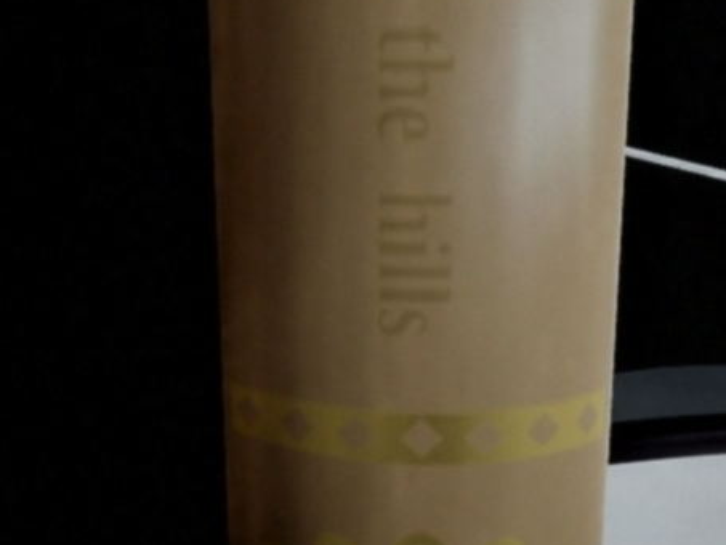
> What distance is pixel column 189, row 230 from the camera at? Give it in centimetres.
Roughly 14.6 centimeters
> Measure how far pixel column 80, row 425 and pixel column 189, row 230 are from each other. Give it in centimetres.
Roughly 4.7 centimeters
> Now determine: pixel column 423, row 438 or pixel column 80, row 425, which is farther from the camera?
Pixel column 80, row 425
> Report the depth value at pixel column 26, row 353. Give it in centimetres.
Roughly 10.6 centimeters
